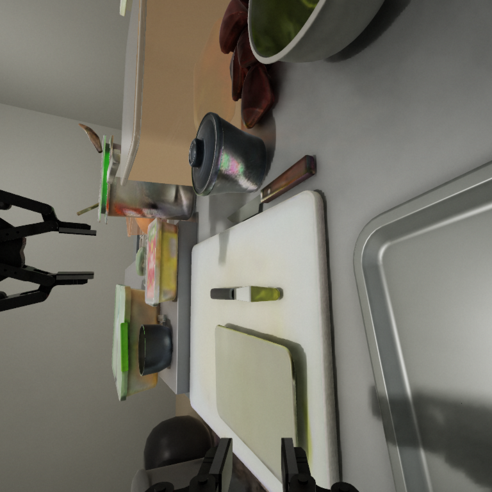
I need to line up with pixel (213, 234). How far sideways?
=> left: 97 millimetres
I need to line up with the dark lidded container @ (239, 148). How far sideways?
=> left: 28 millimetres
I need to line up with the knife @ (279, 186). How far sideways?
=> right: 19 millimetres
I need to line up with the rounded rectangular slab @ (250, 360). How far sideways?
=> left: 13 millimetres
